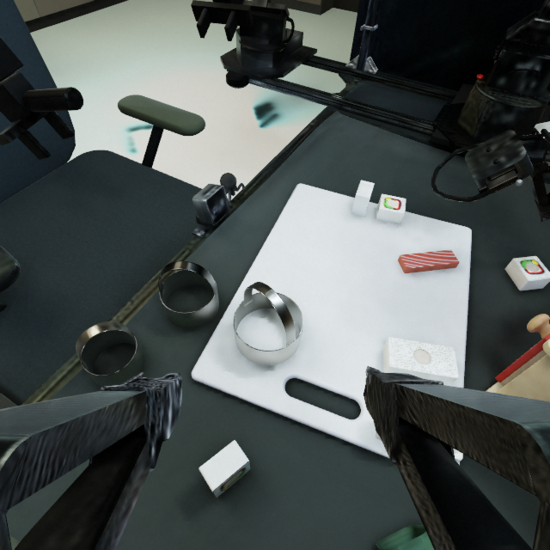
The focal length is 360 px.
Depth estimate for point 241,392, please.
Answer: around 37.2 cm
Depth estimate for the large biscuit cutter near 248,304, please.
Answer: around 41.6 cm
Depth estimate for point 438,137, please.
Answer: around 67.3 cm
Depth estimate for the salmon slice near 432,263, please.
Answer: around 47.6 cm
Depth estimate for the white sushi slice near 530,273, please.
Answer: around 46.6 cm
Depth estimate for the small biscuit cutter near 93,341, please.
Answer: around 38.1 cm
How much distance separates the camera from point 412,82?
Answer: around 82.3 cm
